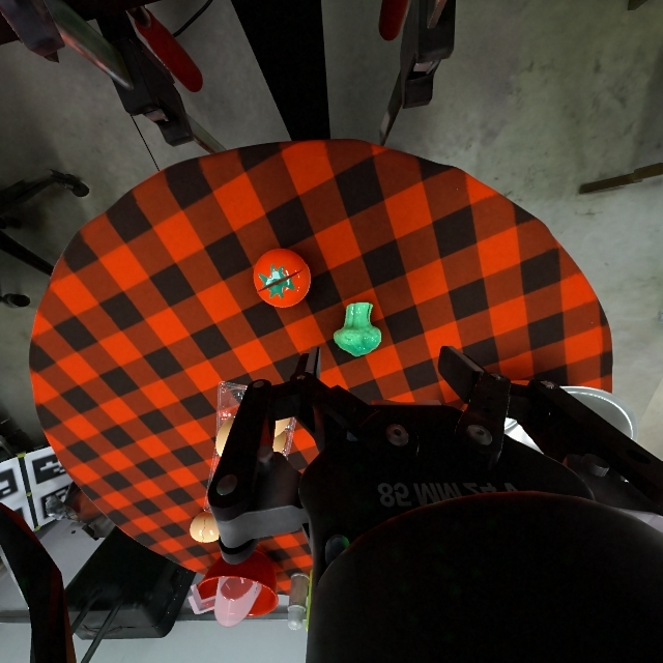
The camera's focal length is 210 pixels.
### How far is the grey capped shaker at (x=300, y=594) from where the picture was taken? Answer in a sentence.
The depth is 460 mm.

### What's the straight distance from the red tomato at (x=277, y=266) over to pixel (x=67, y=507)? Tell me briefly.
About 1866 mm, straight-line.

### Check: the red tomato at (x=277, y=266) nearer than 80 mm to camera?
No.

